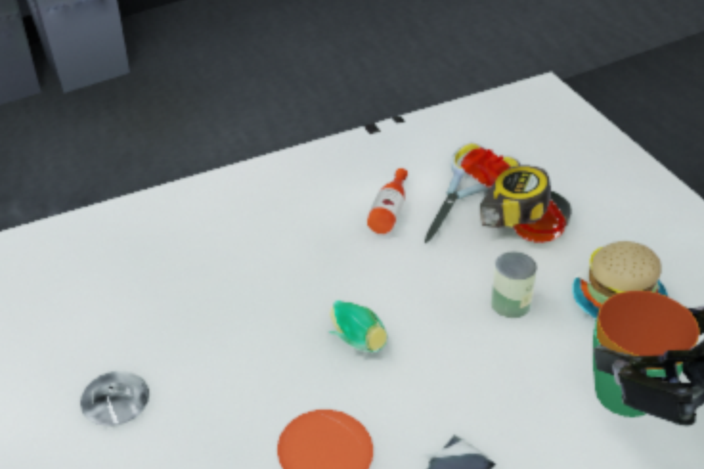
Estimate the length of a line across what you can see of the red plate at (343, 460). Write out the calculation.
Physical size ≈ 9.4 cm
Opposite edges: (277, 450), (372, 450)
Size in pixels = 372 − 277 = 95 px
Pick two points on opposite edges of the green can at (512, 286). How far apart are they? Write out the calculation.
Physical size ≈ 7.3 cm
Opposite edges: (507, 317), (518, 252)
Size in pixels = √((518 − 507)² + (317 − 252)²) = 66 px
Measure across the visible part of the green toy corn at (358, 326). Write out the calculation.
Physical size ≈ 6.4 cm
Opposite edges: (331, 317), (388, 336)
Size in pixels = √((388 − 331)² + (336 − 317)²) = 60 px
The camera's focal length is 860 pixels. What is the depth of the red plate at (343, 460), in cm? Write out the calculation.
Depth = focal length × physical size ÷ size in pixels = 860 × 9.4 ÷ 95 = 85.1 cm
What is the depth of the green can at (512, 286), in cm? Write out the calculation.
Depth = focal length × physical size ÷ size in pixels = 860 × 7.3 ÷ 66 = 95.1 cm
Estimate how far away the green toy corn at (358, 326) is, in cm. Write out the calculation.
Depth = focal length × physical size ÷ size in pixels = 860 × 6.4 ÷ 60 = 91.7 cm
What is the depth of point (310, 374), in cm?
93.4
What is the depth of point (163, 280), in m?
1.062
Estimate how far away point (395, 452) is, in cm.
85.3
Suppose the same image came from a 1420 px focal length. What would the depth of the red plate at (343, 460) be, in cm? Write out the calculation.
Depth = focal length × physical size ÷ size in pixels = 1420 × 9.4 ÷ 95 = 140.5 cm
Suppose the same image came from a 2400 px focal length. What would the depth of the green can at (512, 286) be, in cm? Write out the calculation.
Depth = focal length × physical size ÷ size in pixels = 2400 × 7.3 ÷ 66 = 265.5 cm
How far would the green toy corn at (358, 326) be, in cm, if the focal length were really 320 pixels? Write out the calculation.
Depth = focal length × physical size ÷ size in pixels = 320 × 6.4 ÷ 60 = 34.1 cm
